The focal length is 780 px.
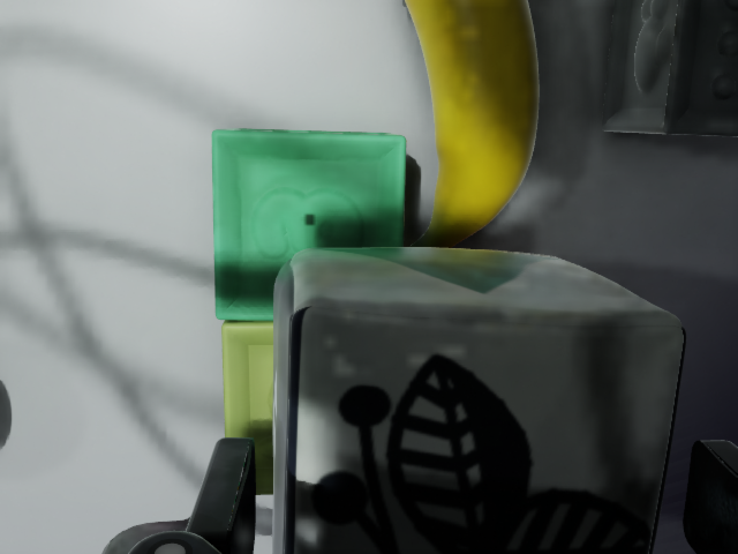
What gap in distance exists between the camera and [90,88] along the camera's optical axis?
26.3cm

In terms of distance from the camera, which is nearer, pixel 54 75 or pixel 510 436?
pixel 510 436

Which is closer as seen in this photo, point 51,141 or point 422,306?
point 422,306

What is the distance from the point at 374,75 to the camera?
0.877 feet

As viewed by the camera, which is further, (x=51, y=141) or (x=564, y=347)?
(x=51, y=141)

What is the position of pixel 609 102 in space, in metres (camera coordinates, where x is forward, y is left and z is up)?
(0.269, -0.083, 0.060)

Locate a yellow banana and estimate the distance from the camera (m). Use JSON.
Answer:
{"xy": [469, 58], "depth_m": 0.234}

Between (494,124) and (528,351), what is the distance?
0.109 m

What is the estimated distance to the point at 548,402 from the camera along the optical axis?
0.151 m

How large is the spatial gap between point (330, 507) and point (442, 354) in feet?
0.123

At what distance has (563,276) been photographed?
0.180 metres

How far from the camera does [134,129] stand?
0.267 m

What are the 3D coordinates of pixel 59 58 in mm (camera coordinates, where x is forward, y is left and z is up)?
(261, 103, 73)

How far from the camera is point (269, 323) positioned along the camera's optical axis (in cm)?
22.8

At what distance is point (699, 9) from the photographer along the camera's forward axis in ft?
0.719

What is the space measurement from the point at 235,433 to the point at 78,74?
0.131 meters

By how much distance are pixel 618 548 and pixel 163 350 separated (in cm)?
17.8

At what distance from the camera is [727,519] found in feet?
0.458
